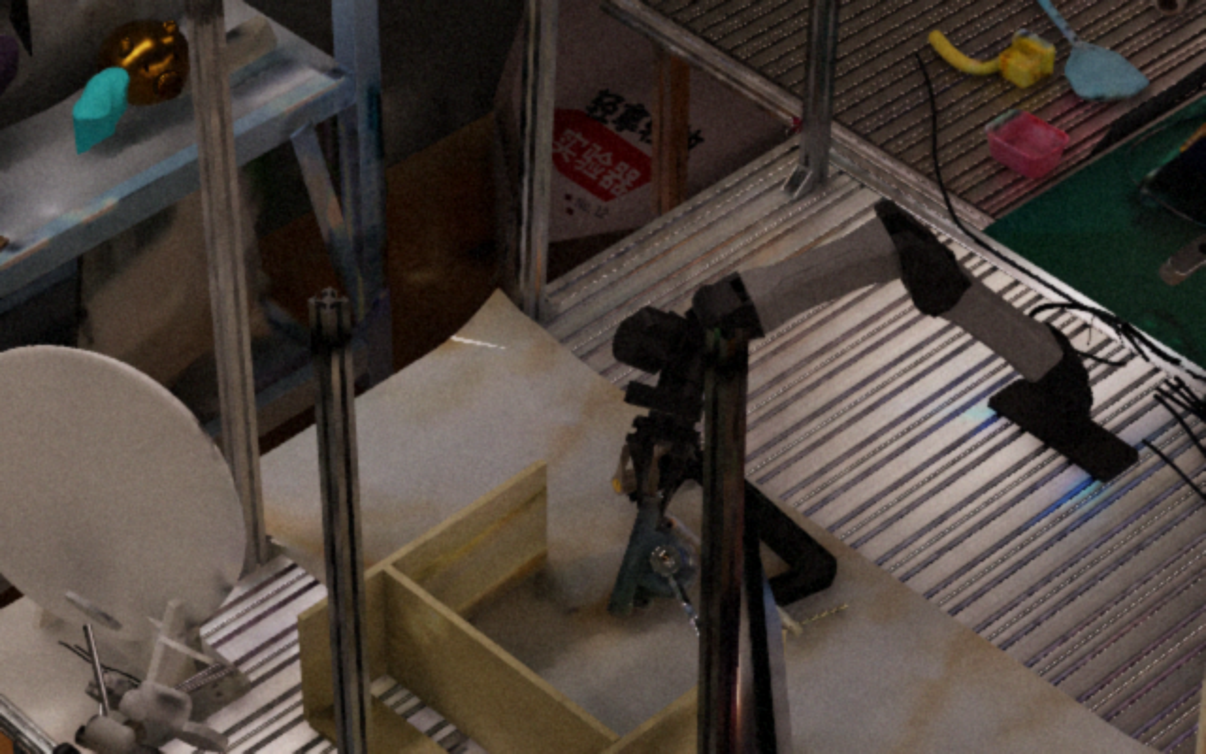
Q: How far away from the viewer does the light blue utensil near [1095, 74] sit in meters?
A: 5.37
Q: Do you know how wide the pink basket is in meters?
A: 0.11
